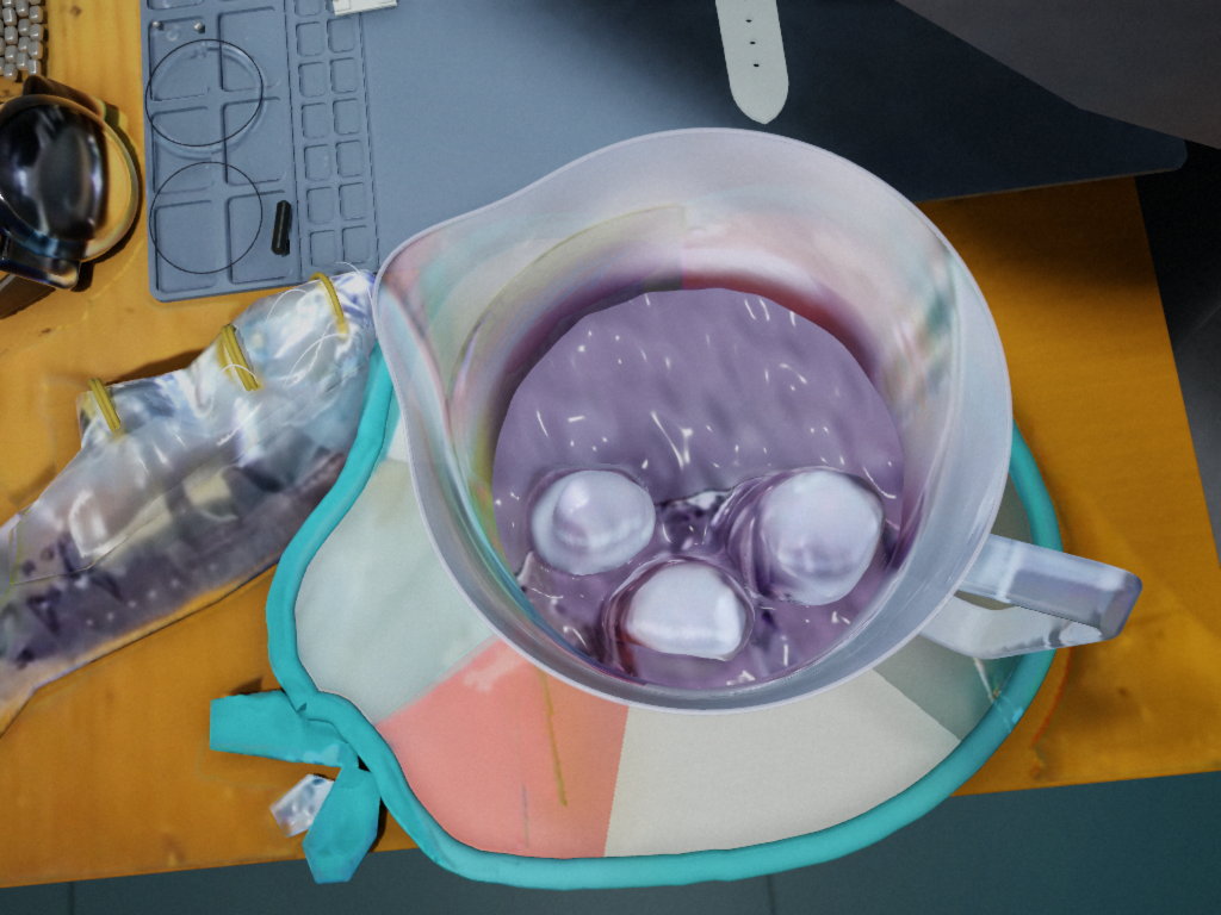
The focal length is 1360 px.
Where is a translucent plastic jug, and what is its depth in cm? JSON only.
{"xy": [625, 358], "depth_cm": 31.5}
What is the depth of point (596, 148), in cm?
37.3
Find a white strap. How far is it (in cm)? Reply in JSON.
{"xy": [751, 86], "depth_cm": 37.1}
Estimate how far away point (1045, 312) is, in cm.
35.7
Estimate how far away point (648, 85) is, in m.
0.378
